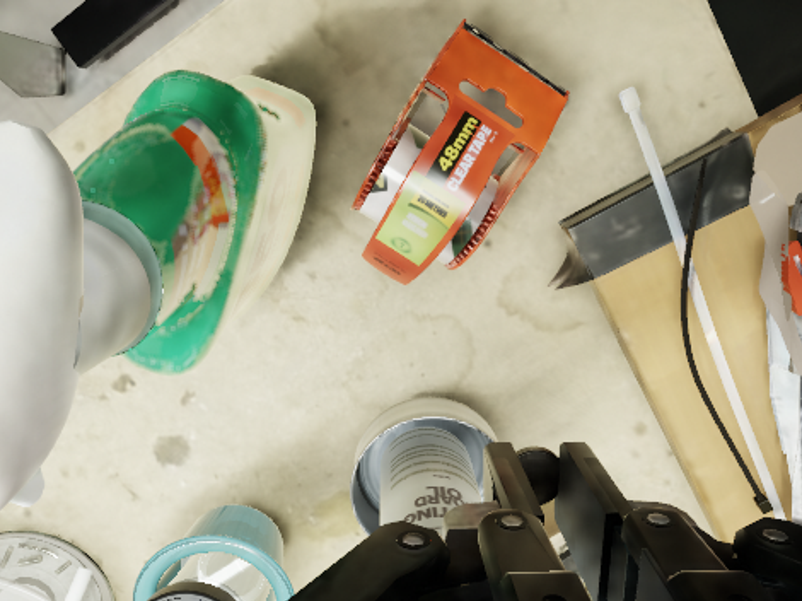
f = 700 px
To grasp the orange tape dispenser, the gripper must open about 2.4 inches.
From the orange tape dispenser at [490, 115] to the wooden board at [637, 243] it is 4.2 inches.
Between the white zip tie at [778, 514] and the orange tape dispenser, the object deeper in the scene is the white zip tie.
From the lens, the wooden board at [637, 243] is about 13.5 inches away.
